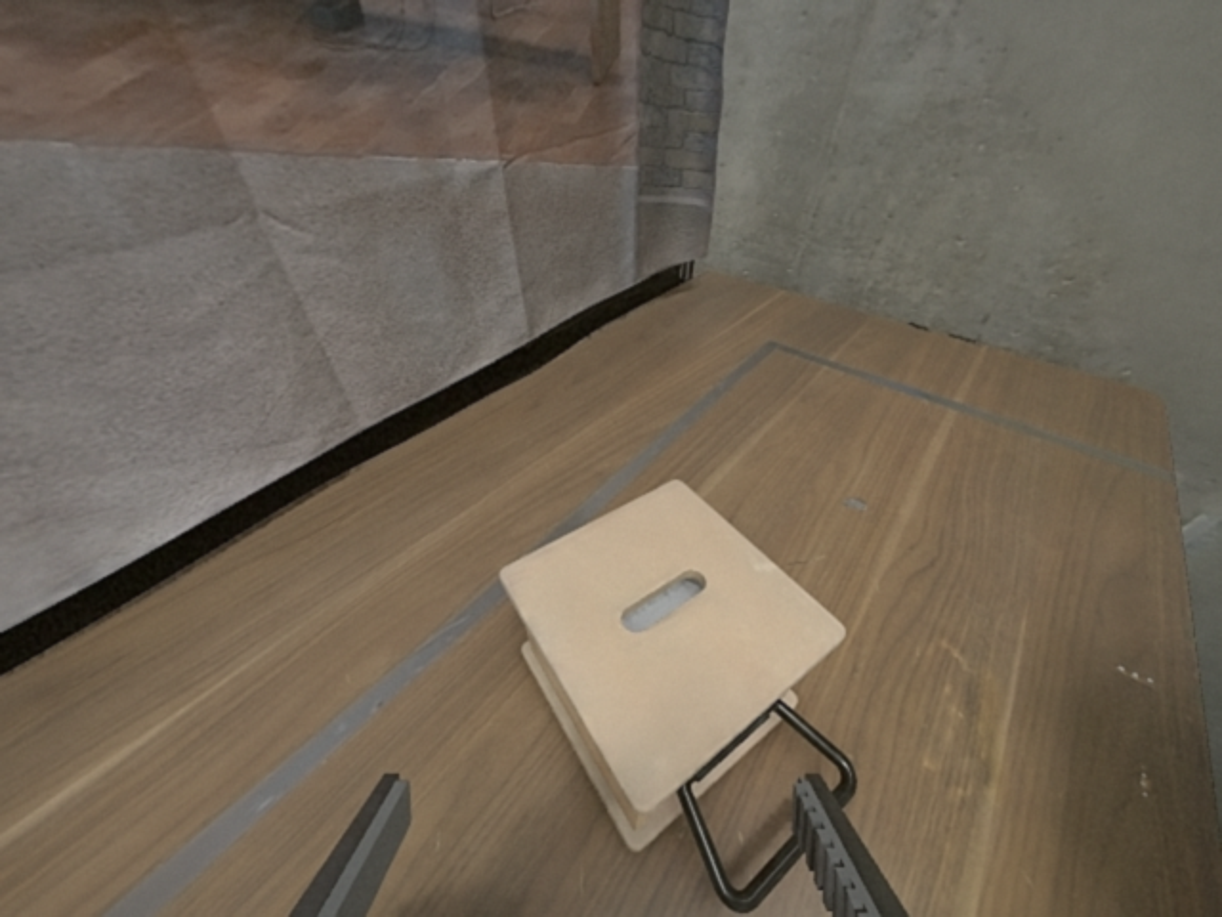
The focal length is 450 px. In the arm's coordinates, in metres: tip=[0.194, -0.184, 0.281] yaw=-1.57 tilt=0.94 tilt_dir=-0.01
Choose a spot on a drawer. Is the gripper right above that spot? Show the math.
Drawer: pixel (690, 805)
Where the gripper would land: (603, 891)
Offset right in the picture: about 0.045 m
Offset up in the picture: about 0.028 m
Picture right, in the arm's axes = (cos(yaw), sin(yaw)) = (cos(-1.57), sin(-1.57)) = (0.001, -1.000)
Picture up, in the arm's axes = (-sin(yaw), cos(yaw)) = (1.000, 0.001)
Move = offset right * picture right + offset up * picture up = 0.045 * (0.001, -1.000) + 0.028 * (1.000, 0.001) = (0.028, -0.045) m
Goal = tip + move = (0.194, -0.184) + (0.028, -0.045) = (0.222, -0.229) m
Distance to move = sqrt(0.028^2 + (-0.045)^2) = 0.053 m
Lined up (within 0.02 m)? 0.053 >= 0.02, so no
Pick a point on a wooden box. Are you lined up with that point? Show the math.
Wooden box: pixel (621, 715)
Where the gripper would land: (603, 891)
Offset right in the picture: about 0.008 m
Offset up in the picture: about 0.054 m
Picture right, in the arm's axes = (cos(yaw), sin(yaw)) = (cos(-1.57), sin(-1.57)) = (0.001, -1.000)
Picture up, in the arm's axes = (-sin(yaw), cos(yaw)) = (1.000, 0.001)
Move = offset right * picture right + offset up * picture up = 0.008 * (0.001, -1.000) + 0.054 * (1.000, 0.001) = (0.054, -0.008) m
Goal = tip + move = (0.194, -0.184) + (0.054, -0.008) = (0.248, -0.192) m
Distance to move = sqrt(0.054^2 + (-0.008)^2) = 0.055 m
Lined up (within 0.02 m)? 0.055 >= 0.02, so no
